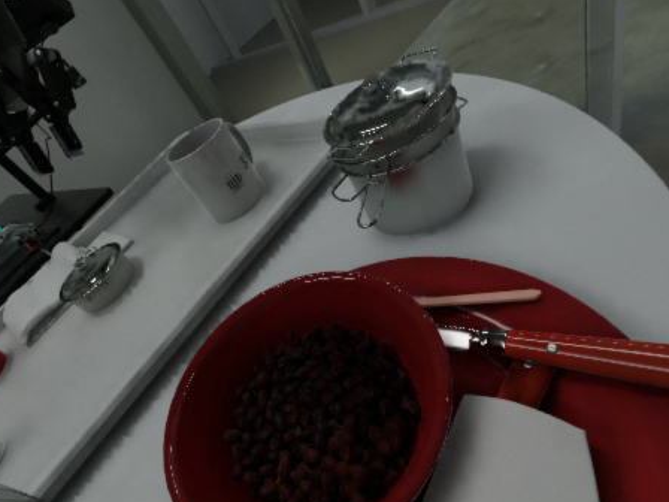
Query: Say the depth of the white napkin near (x=518, y=481).
Result: about 6.1 inches
Query: Say the depth of the white mug near (x=230, y=175).
Result: about 17.6 inches
Query: Say the depth of the point at (x=54, y=129).
Result: about 16.1 inches
Query: Say the depth of the point at (x=163, y=304).
Result: about 16.3 inches
Query: Say the depth of the point at (x=613, y=489).
Result: about 6.4 inches
